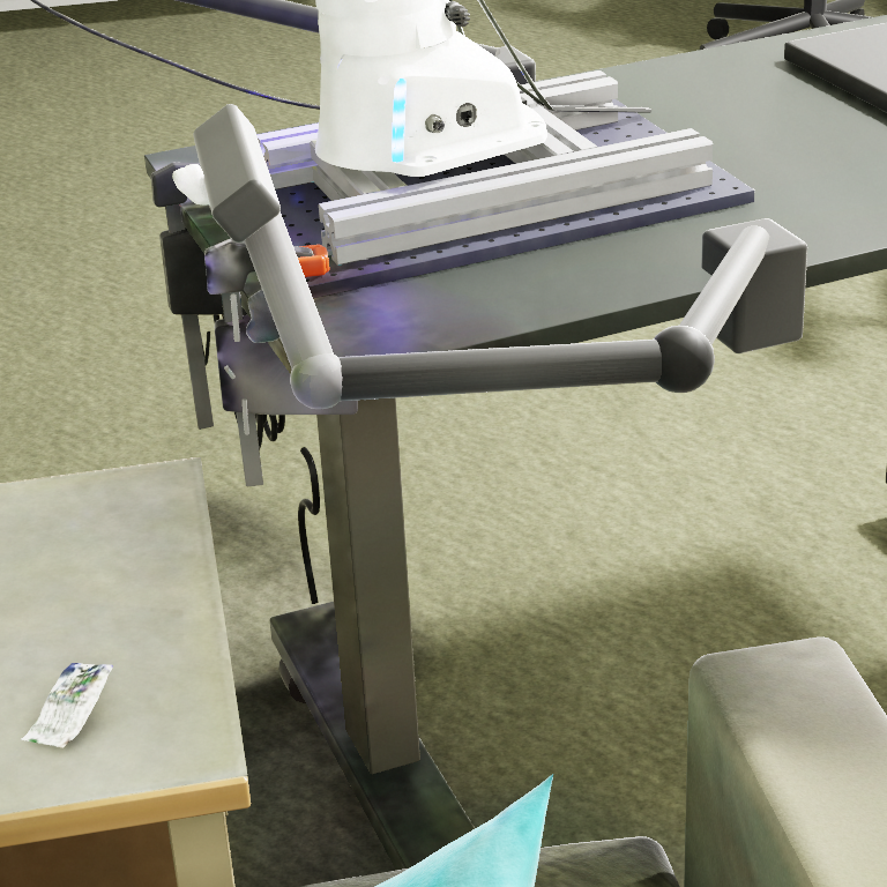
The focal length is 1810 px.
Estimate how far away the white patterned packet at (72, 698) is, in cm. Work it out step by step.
Actual size ≈ 8.0 cm
Edges: (45, 743), (92, 665)
Apparent size = √((92 - 45)² + (743 - 665)²) = 91 px
Distance from the camera = focal length · actual size / apparent size = 1810 · 8.0 / 91 = 159.1 cm
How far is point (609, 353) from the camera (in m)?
1.248
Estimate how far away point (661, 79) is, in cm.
206.1
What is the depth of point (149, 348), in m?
3.232
